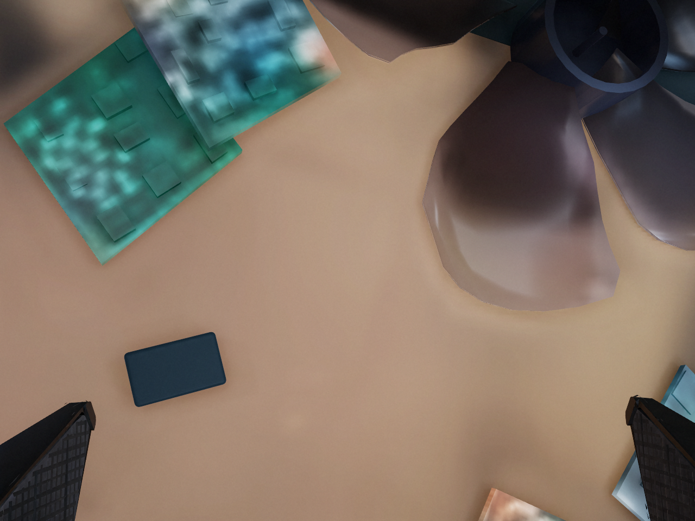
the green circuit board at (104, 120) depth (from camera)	17 centimeters
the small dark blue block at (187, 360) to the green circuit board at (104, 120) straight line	6 centimeters
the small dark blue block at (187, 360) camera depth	16 centimeters
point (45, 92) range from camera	16 centimeters
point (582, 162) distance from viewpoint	18 centimeters
